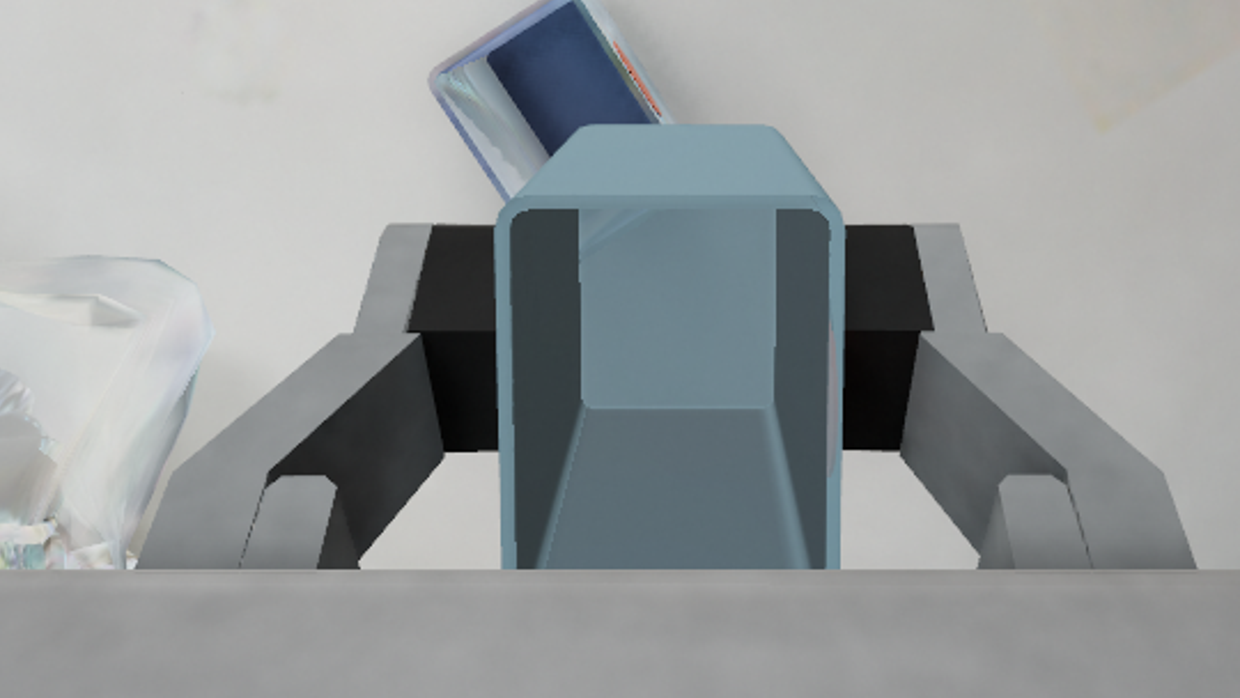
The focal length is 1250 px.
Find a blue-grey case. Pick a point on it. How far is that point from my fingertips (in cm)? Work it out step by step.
Where the fingertips would meet: pixel (673, 259), depth ≈ 13.6 cm
Blue-grey case: pixel (678, 246), depth ≈ 17.5 cm
Ahead = object depth - fingertip depth = 17.5 - 13.6 = 3.9 cm
Right of the fingertips ≈ 0.0 cm
Down from the fingertips ≈ 0.1 cm
Total distance = √(ahead² + right² + down²) = √(3.9² + 0.0² + 0.1²) = 3.9 cm
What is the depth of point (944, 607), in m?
0.08
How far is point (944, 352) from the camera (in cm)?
11.3
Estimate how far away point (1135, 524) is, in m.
0.10
